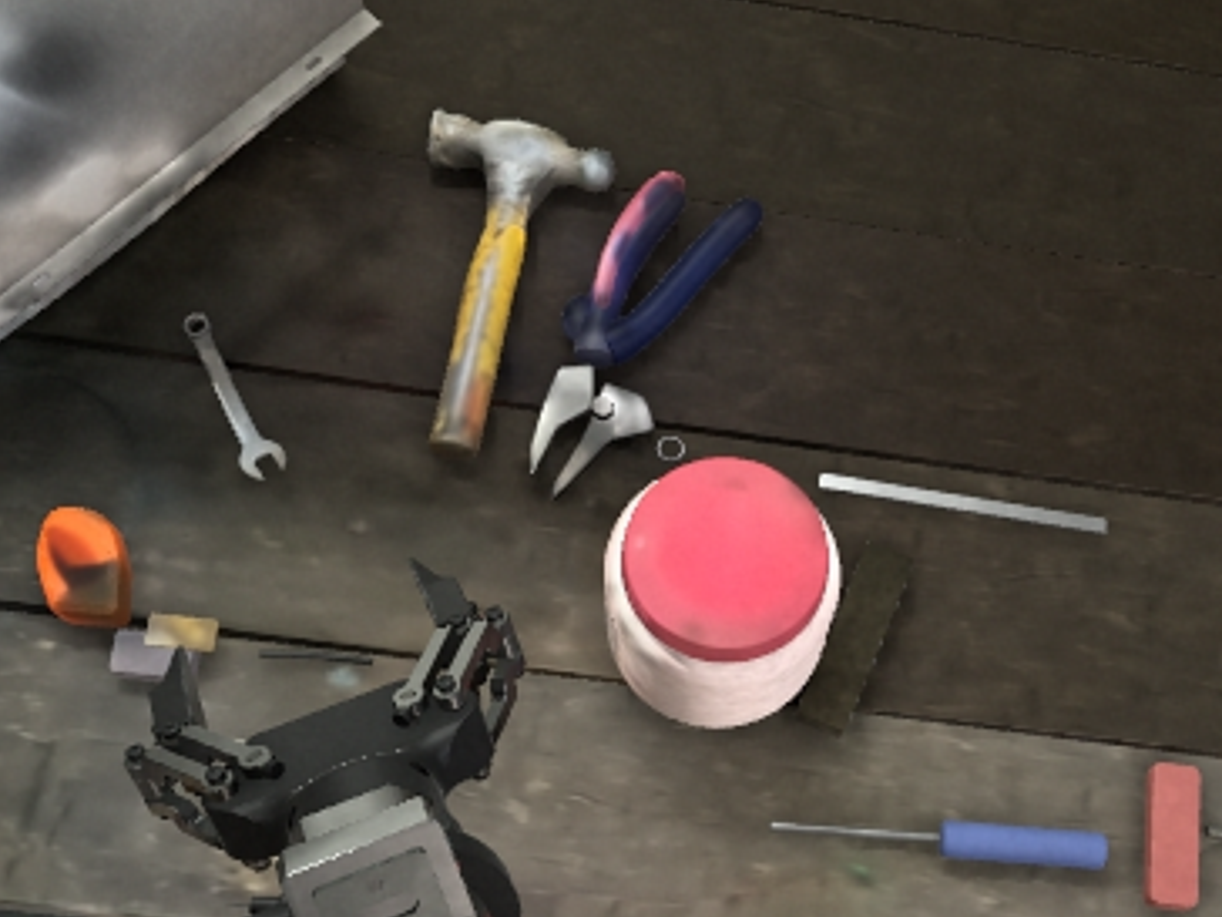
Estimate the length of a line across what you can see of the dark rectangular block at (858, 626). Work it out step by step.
Physical size ≈ 10.6 cm
Edges: (817, 728), (890, 551)
Apparent size = √((890 − 817)² + (728 − 551)²) = 191 px
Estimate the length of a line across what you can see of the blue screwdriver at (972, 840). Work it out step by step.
Physical size ≈ 17.4 cm
Edges: (772, 825), (1107, 851)
Apparent size = √((1107 − 772)² + (851 − 825)²) = 336 px
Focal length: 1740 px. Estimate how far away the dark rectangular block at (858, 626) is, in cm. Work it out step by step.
Depth = focal length × physical size / apparent size = 1740 × 10.6 / 191 = 96.6 cm
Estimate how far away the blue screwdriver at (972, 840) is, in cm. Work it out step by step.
Depth = focal length × physical size / apparent size = 1740 × 17.4 / 336 = 90.1 cm
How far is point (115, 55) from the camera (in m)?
0.846
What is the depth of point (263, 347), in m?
0.956
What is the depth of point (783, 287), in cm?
101.1
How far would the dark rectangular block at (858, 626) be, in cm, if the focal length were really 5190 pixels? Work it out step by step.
Depth = focal length × physical size / apparent size = 5190 × 10.6 / 191 = 288.0 cm
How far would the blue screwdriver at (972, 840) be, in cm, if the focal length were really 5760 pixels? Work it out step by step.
Depth = focal length × physical size / apparent size = 5760 × 17.4 / 336 = 298.3 cm
